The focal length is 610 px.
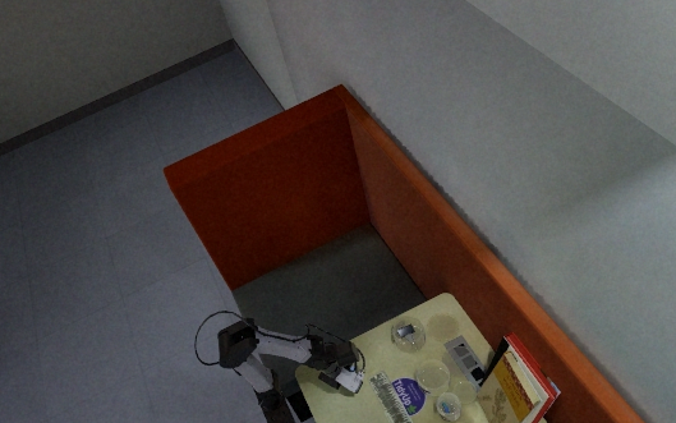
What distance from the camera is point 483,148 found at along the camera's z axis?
4.896ft

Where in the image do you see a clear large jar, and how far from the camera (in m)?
(418,338), 1.924 m

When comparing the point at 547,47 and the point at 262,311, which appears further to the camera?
the point at 262,311

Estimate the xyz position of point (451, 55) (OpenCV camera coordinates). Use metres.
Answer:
(0.262, -0.360, 1.419)

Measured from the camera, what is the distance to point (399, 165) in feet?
6.49

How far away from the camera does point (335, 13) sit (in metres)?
2.07

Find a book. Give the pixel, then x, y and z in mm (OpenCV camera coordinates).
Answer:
(514, 394), at (470, 488, 1637)

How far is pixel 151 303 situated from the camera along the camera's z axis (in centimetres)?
325.1

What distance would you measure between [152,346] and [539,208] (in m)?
2.31

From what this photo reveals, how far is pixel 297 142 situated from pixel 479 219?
80.5cm

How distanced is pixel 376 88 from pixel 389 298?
2.897 feet

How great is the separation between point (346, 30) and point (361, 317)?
1.11m

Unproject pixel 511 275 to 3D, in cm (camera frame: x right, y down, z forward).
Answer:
(46.1, 17.0, 163.2)

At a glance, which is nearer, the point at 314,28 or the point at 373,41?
the point at 373,41

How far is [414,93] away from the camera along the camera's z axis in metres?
1.74

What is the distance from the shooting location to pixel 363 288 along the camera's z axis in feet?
8.30

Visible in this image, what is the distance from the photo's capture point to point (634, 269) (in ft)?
3.74

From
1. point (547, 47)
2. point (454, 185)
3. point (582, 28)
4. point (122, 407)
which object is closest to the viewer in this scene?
point (582, 28)

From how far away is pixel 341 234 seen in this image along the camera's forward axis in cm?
273.2
